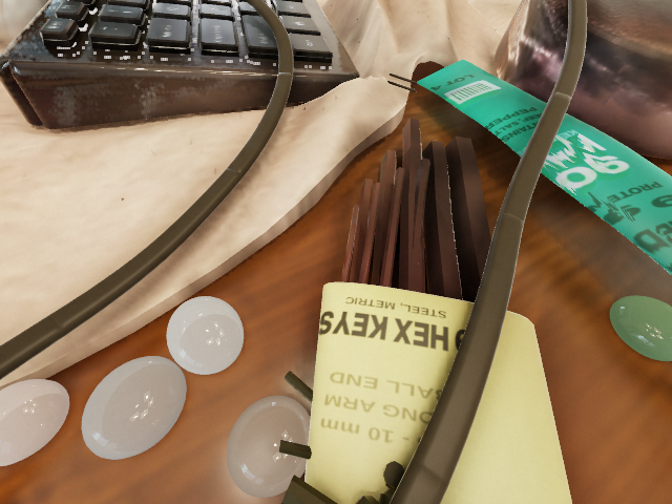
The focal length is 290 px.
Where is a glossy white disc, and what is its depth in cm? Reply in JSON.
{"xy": [196, 331], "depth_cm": 7.0}
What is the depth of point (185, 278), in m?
0.080
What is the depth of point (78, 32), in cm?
11.3
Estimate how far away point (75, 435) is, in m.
0.063
